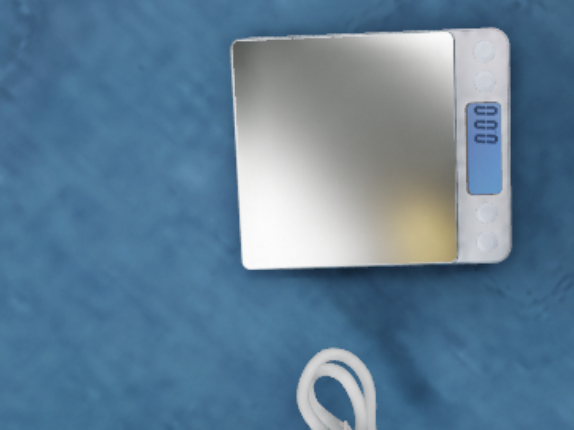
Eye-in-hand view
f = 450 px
Question: Could you estimate how far point (313, 180) is from the camera?
Answer: 19cm

Question: Is point (457, 111) nearer the camera than point (198, 97), or is it the reverse?
Answer: Point (457, 111)

Question: What's the distance from my viewpoint to the kitchen scale at (397, 183)?
Answer: 19cm

Question: Is the separation between point (454, 281) and the camera under 50cm? Answer yes or no.
Answer: Yes

Question: Say the depth of point (401, 424).
Answer: 22cm

Question: Can you estimate how far point (198, 97) is from the kitchen scale at (397, 183)?
Answer: 10cm

Question: camera to point (557, 122) distance pls
Answer: 19cm

